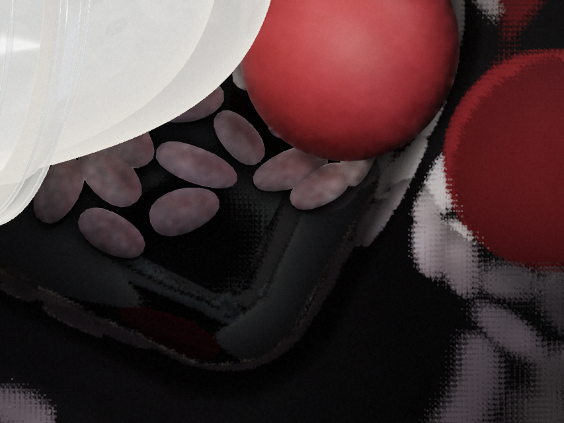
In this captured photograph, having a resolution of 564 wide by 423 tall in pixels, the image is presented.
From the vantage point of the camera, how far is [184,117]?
19.4 cm

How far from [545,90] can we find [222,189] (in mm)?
86

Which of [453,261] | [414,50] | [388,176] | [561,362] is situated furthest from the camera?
[388,176]

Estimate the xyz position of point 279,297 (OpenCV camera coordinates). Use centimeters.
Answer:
(-0.1, 1.8, 19.5)

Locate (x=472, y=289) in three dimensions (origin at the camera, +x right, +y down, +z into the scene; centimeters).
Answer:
(2.5, 1.0, 11.8)

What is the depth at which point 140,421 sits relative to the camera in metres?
0.137

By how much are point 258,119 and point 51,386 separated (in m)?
0.087

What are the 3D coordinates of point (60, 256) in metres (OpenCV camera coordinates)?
(-0.047, 0.009, 0.192)

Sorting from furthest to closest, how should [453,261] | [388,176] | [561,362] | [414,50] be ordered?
[388,176] → [414,50] → [453,261] → [561,362]

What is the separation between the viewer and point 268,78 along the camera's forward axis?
0.537 feet

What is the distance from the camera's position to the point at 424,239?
15.2 cm

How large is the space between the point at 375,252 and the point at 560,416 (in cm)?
10.0

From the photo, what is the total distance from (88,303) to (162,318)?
16 mm

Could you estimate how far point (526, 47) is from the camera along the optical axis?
14.9 centimetres

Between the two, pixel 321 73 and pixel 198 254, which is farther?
pixel 198 254

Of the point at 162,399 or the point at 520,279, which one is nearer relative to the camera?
the point at 520,279

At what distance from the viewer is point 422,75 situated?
6.22 inches

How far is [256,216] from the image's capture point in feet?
0.650

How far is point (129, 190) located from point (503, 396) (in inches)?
4.48

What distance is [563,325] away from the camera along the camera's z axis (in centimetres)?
8.9

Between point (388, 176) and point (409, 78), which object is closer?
point (409, 78)

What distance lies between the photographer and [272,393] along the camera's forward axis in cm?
17.3
